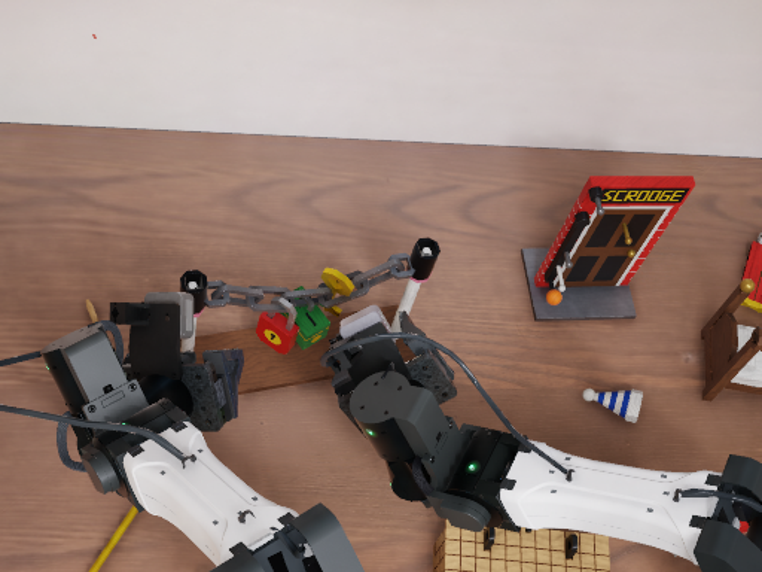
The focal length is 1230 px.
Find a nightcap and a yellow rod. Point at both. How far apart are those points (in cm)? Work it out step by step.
Nightcap: at (628, 408), depth ≈ 142.9 cm
Yellow rod: at (119, 534), depth ≈ 127.1 cm
Gap across the image ≈ 56.8 cm
Depth gap = 142.9 − 127.1 = 15.8 cm
Total distance = √(gap across the image² + depth gap²) = √(56.8² + 15.8²) = 59.0 cm
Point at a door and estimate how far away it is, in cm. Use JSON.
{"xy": [588, 277], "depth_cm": 151.3}
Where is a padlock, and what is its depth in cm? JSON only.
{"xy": [273, 334], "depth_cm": 133.0}
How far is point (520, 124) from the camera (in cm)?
159.3
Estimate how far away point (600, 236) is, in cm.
142.8
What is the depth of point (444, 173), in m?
1.59
